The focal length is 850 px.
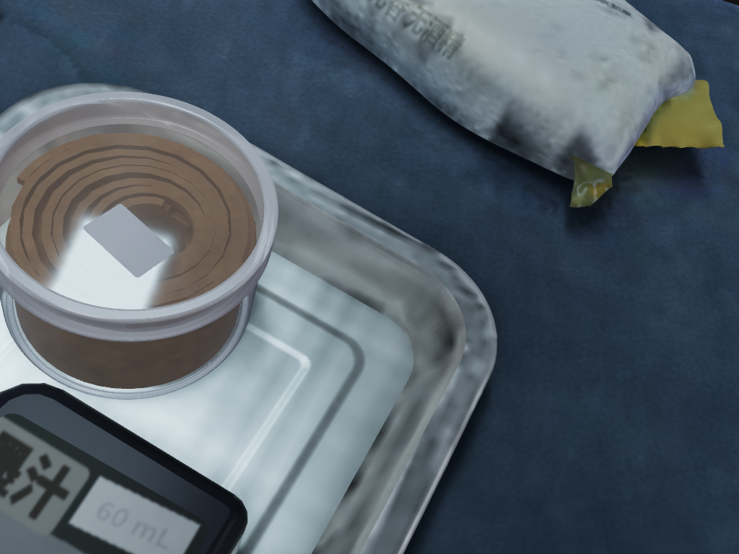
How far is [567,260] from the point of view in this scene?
1.107 ft

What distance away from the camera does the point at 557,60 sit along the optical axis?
1.099 ft

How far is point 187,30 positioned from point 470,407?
203 millimetres

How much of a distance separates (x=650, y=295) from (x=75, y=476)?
22.6cm

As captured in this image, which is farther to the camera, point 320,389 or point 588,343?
point 588,343

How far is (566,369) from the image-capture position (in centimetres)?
30.8

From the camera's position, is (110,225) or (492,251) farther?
(492,251)

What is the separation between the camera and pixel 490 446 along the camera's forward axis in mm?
283

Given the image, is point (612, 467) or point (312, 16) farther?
point (312, 16)

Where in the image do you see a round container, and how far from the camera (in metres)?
[137, 198], 0.238 metres

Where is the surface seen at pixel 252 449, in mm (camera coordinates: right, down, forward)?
(-36, 53, 261)

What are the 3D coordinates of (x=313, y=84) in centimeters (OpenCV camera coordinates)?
(-2.4, -8.1, 35.9)

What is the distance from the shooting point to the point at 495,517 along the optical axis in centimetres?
26.9

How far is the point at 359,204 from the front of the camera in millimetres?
328

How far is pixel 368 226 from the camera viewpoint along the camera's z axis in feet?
0.968

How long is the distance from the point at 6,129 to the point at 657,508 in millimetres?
251

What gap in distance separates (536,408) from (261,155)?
0.429 ft

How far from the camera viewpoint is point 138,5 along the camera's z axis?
1.185 ft
